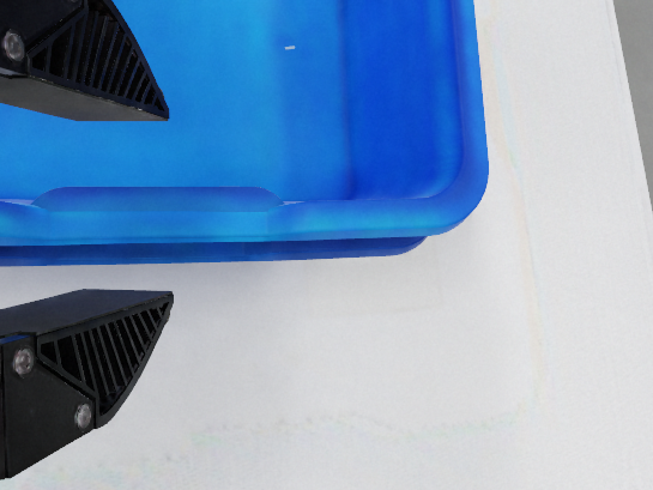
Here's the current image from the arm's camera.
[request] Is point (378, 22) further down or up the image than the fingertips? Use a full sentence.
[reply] In the image, point (378, 22) appears further up.
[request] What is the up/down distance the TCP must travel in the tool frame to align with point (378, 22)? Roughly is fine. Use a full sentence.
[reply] The end-effector-frame vertical offset from the gripper line to point (378, 22) comes out to 8 cm up.
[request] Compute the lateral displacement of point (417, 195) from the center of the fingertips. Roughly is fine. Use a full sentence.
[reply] The lateral offset of point (417, 195) from the gripper fingertips is 7 cm right.
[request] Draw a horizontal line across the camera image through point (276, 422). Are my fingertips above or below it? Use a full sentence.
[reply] The fingertips appear above point (276, 422) in the camera image.
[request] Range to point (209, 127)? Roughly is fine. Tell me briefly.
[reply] The distance from the camera to point (209, 127) is 31 cm.
